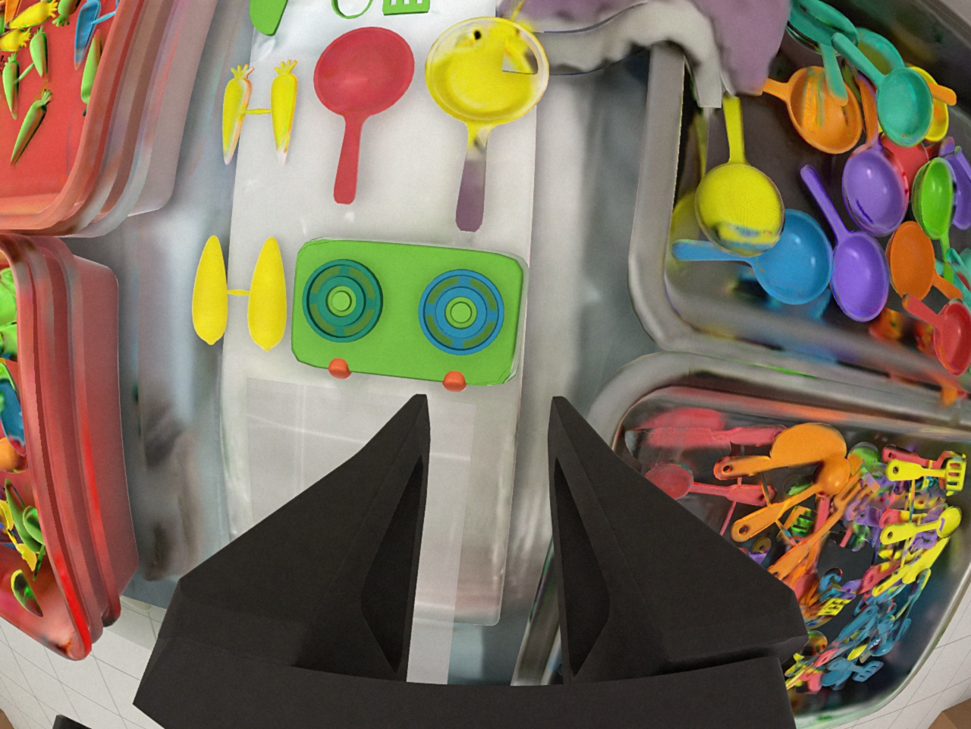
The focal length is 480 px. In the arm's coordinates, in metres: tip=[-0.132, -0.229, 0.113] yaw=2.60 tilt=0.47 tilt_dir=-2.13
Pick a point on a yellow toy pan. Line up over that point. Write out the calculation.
Yellow toy pan: pixel (722, 205)
Spot straight below the gripper: (489, 369)
Error right in the picture ~ 0.092 m
Error up in the picture ~ 0.066 m
Picture right, in the arm's axes = (cos(yaw), sin(yaw)) = (cos(2.60), sin(2.60)) = (-0.857, 0.516)
Picture up, in the arm's axes = (-sin(yaw), cos(yaw)) = (-0.516, -0.857)
Move = error right * picture right + error up * picture up = 0.092 * (-0.857, 0.516) + 0.066 * (-0.516, -0.857) = (-0.113, -0.009) m
Target = tip + move = (-0.132, -0.229) + (-0.113, -0.009) = (-0.245, -0.238) m
Distance to move = sqrt((-0.113)**2 + (-0.009)**2) = 0.113 m
Lined up already (within 0.02 m)? 0.113 >= 0.02, so no
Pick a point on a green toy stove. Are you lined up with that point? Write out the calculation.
Green toy stove: pixel (479, 328)
Spot straight below the gripper: (489, 369)
Error right in the picture ~ -0.004 m
Error up in the picture ~ 0.015 m
Picture right, in the arm's axes = (cos(yaw), sin(yaw)) = (cos(2.60), sin(2.60)) = (-0.857, 0.516)
Picture up, in the arm's axes = (-sin(yaw), cos(yaw)) = (-0.516, -0.857)
Move = error right * picture right + error up * picture up = -0.004 * (-0.857, 0.516) + 0.015 * (-0.516, -0.857) = (-0.004, -0.015) m
Target = tip + move = (-0.132, -0.229) + (-0.004, -0.015) = (-0.136, -0.244) m
Distance to move = sqrt((-0.004)**2 + (-0.015)**2) = 0.016 m
Lined up (within 0.02 m)? 0.016 < 0.02, so yes
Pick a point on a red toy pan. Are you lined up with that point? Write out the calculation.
Red toy pan: pixel (384, 62)
Spot straight below the gripper: (489, 369)
Error right in the picture ~ -0.044 m
Error up in the picture ~ 0.123 m
Picture right, in the arm's axes = (cos(yaw), sin(yaw)) = (cos(2.60), sin(2.60)) = (-0.857, 0.516)
Picture up, in the arm's axes = (-sin(yaw), cos(yaw)) = (-0.516, -0.857)
Move = error right * picture right + error up * picture up = -0.044 * (-0.857, 0.516) + 0.123 * (-0.516, -0.857) = (-0.026, -0.128) m
Target = tip + move = (-0.132, -0.229) + (-0.026, -0.128) = (-0.158, -0.357) m
Distance to move = sqrt((-0.026)**2 + (-0.128)**2) = 0.131 m
Lined up (within 0.02 m)? 0.131 >= 0.02, so no
